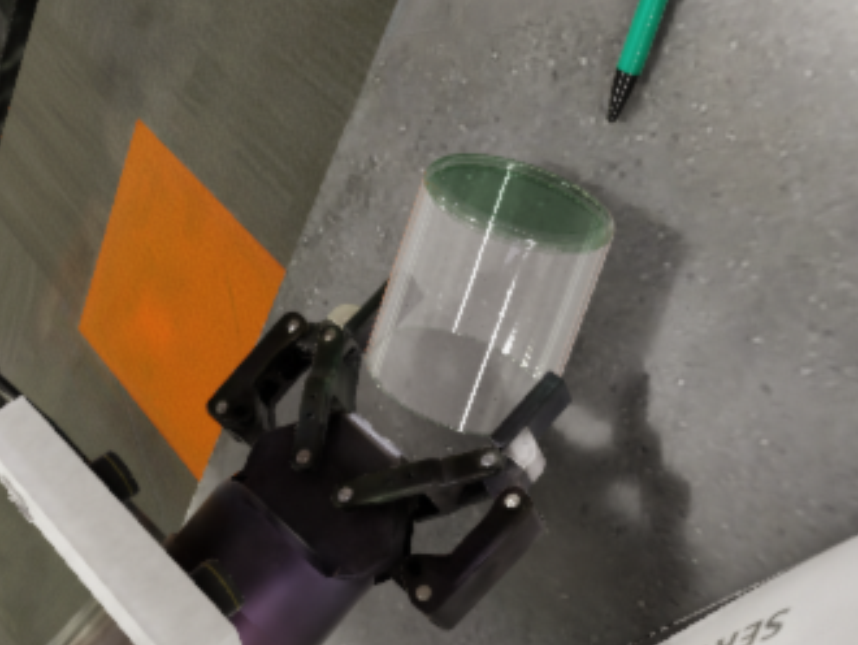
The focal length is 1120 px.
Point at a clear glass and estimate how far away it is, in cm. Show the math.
Position in the image: (448, 347)
Edges: (441, 429), (529, 164)
Size in pixels = sqrt((529 - 441)^2 + (429 - 164)^2) = 279 px
Actual size ≈ 11.4 cm
Distance = focal length * actual size / size in pixels = 1120 * 11.4 / 279 = 45.8 cm
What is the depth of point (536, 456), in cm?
43.2
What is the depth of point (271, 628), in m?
0.419
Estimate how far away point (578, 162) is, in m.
0.474
